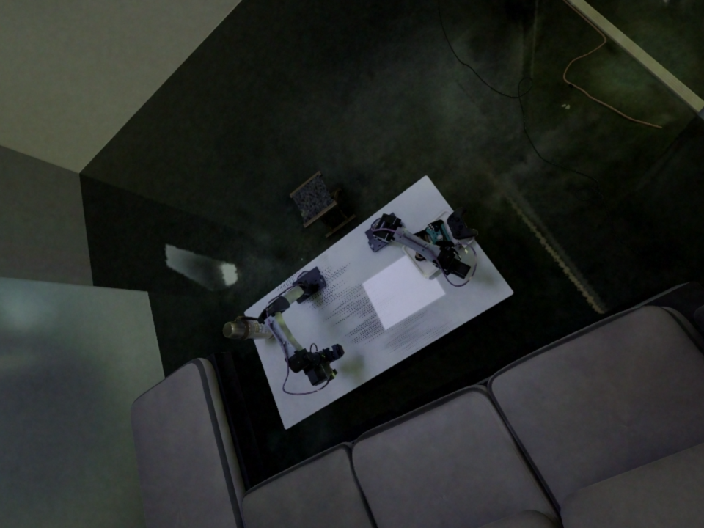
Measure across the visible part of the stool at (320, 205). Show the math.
Real size ≈ 40.1 cm
Endpoints: (304, 182), (338, 230)
Apparent size = √((338 − 304)² + (230 − 182)²) = 59 px
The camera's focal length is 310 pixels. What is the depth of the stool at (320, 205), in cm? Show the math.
Depth = focal length × real size / apparent size = 310 × 40.1 / 59 = 210.7 cm
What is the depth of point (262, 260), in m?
2.479
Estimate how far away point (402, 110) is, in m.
2.220
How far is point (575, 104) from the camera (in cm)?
176.3
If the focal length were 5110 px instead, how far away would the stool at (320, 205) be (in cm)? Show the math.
Depth = focal length × real size / apparent size = 5110 × 40.1 / 59 = 3473.1 cm
